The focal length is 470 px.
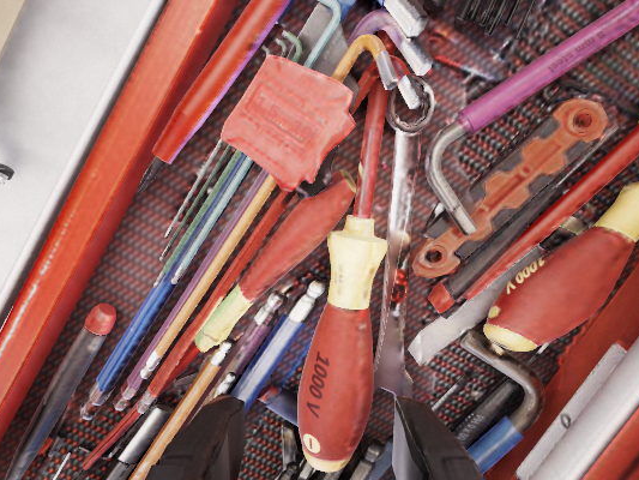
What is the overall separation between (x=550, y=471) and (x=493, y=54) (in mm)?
161

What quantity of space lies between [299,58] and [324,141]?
0.111 feet

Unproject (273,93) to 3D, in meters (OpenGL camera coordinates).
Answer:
(-0.017, 0.053, -0.172)

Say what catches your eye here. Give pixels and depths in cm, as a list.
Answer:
- orange bit holder (567, 138): 20.6 cm

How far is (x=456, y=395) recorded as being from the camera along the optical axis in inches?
9.40

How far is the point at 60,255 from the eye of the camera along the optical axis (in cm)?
17.6

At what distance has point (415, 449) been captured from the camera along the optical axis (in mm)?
131

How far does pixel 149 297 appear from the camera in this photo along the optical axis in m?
0.205

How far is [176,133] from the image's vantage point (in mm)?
173

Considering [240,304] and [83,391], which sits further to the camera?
[83,391]

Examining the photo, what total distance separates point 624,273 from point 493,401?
89mm

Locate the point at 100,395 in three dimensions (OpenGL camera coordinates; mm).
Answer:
(-97, -69, -210)

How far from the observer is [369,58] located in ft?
0.650

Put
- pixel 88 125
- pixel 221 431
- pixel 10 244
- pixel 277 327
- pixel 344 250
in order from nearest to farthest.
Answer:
1. pixel 221 431
2. pixel 88 125
3. pixel 344 250
4. pixel 277 327
5. pixel 10 244

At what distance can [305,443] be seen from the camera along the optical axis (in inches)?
8.09

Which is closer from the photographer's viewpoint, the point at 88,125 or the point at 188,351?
the point at 88,125

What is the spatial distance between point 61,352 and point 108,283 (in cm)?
4.0

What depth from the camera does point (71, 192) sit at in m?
0.173
